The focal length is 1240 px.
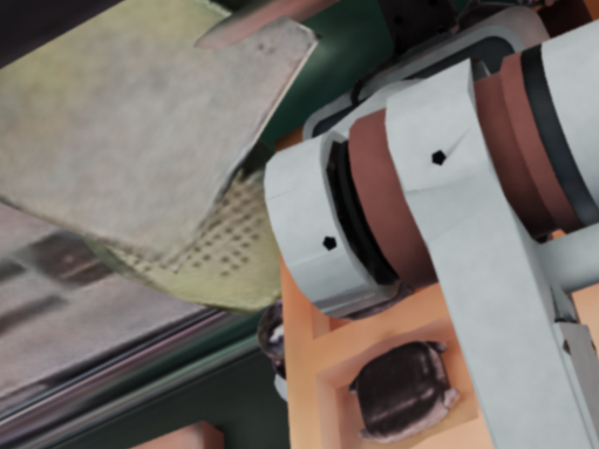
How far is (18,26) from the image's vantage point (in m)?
0.347

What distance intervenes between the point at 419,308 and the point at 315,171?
30.4 cm

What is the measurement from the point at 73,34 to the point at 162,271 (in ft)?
0.692

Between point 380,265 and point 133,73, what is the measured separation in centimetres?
42.0

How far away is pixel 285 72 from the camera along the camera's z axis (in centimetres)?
71.5

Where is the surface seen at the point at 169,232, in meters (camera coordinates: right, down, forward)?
(-0.081, 0.005, 0.773)

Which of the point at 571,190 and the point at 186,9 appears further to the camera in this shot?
the point at 186,9

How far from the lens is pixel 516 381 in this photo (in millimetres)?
279

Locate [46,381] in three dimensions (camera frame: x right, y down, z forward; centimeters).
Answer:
(-19.5, 12.1, 95.6)

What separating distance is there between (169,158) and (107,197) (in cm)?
4.3

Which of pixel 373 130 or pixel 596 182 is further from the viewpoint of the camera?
pixel 373 130

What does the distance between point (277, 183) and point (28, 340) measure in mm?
636

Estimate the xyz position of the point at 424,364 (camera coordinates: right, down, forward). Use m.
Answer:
(0.059, 0.066, 0.582)

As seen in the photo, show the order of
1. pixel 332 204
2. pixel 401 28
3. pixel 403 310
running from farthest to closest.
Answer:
pixel 403 310 > pixel 401 28 > pixel 332 204

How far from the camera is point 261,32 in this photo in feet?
2.280

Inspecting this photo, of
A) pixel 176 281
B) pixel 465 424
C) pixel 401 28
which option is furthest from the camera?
pixel 176 281

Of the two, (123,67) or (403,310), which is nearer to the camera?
(403,310)

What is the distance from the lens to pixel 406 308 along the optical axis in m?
0.601

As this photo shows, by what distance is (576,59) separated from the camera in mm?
279

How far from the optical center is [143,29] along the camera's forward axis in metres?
0.685

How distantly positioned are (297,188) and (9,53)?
0.343 feet

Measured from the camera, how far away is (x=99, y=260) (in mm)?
836

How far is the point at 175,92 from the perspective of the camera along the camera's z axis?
28.06 inches
